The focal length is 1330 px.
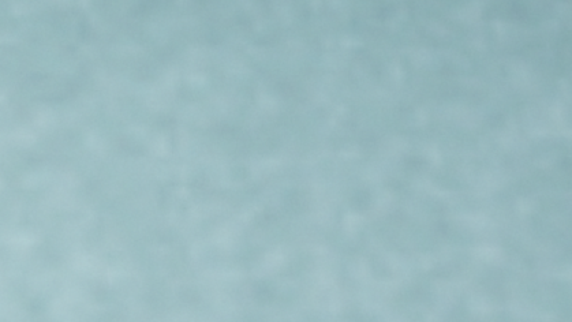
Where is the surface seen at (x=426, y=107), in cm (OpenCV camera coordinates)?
(5.0, -1.9, 47.5)

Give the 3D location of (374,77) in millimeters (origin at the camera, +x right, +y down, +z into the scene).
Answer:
(32, -30, 478)

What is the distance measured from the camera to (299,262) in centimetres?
44.6

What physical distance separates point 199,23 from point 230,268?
0.09 meters

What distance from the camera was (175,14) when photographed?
18.89 inches

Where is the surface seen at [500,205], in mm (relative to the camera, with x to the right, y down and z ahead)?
(73, 15, 463)

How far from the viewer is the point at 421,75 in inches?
18.91

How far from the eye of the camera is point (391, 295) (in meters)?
0.45

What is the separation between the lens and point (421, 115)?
1.554 feet

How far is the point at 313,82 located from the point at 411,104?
36mm

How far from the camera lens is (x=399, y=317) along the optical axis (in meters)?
0.44

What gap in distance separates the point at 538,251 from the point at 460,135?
0.05 metres

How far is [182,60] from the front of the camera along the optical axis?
1.550ft

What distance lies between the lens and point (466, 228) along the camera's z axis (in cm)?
45.8

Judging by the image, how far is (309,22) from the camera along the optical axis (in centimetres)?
48.5
